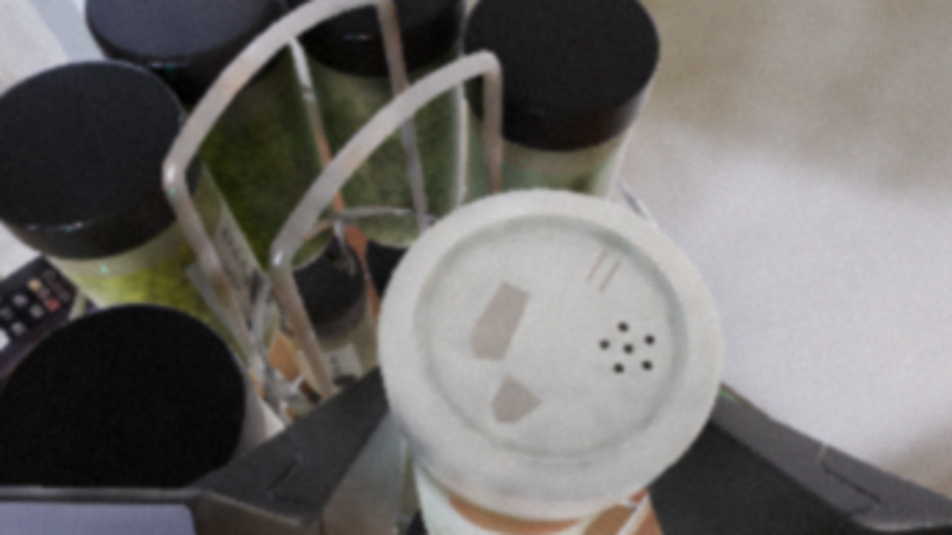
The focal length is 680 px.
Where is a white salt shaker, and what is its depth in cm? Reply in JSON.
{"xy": [542, 412], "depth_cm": 7.8}
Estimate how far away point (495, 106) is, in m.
0.134
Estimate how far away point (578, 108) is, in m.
0.144
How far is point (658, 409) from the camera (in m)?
0.079
